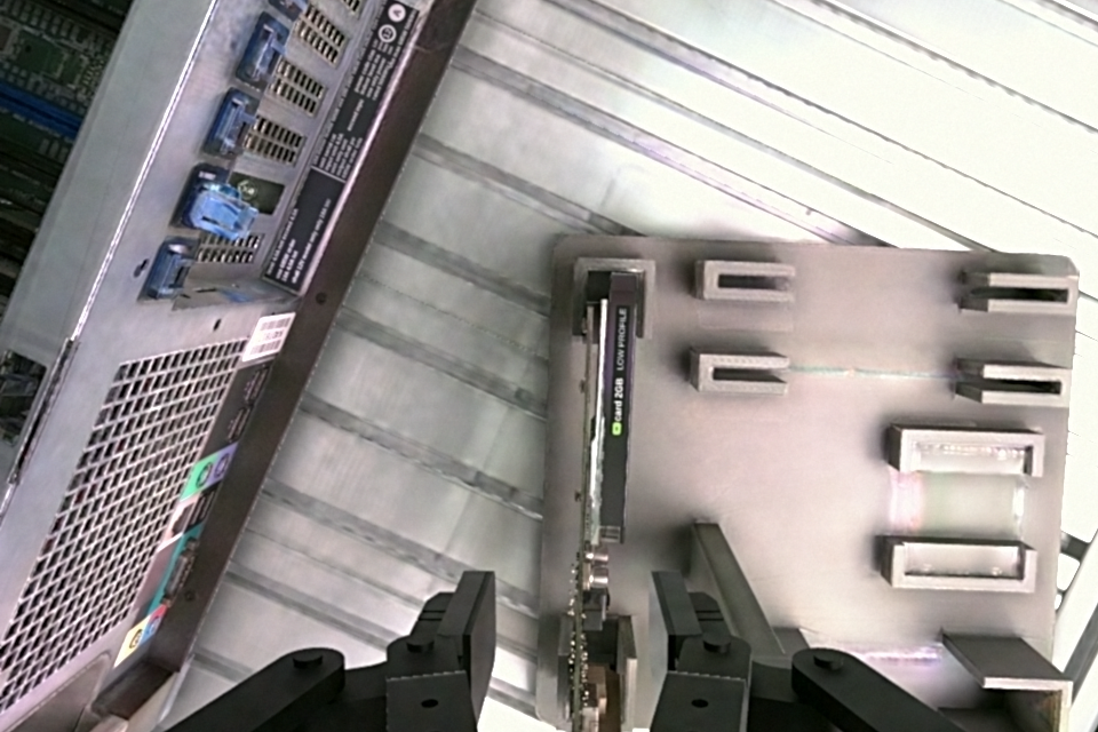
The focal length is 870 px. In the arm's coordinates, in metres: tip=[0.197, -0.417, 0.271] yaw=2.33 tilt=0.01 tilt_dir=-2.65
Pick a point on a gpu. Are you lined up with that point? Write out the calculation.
Gpu: pixel (589, 693)
Going straight down, the gripper lands at: (576, 457)
Gap right in the picture ~ 0.004 m
Gap up in the picture ~ -0.067 m
Picture right, in the arm's axes = (cos(yaw), sin(yaw)) = (cos(2.33), sin(2.33)) = (-0.688, 0.725)
Picture up, in the arm's axes = (-sin(yaw), cos(yaw)) = (-0.725, -0.688)
Move = gap right * picture right + gap up * picture up = 0.004 * (-0.688, 0.725) + (-0.067) * (-0.725, -0.688) = (0.046, 0.049) m
Goal = tip + move = (0.197, -0.417) + (0.046, 0.049) = (0.243, -0.368) m
Length of the move = sqrt(0.046**2 + 0.049**2) = 0.067 m
Lined up (within 0.02 m)? 0.067 >= 0.02, so no
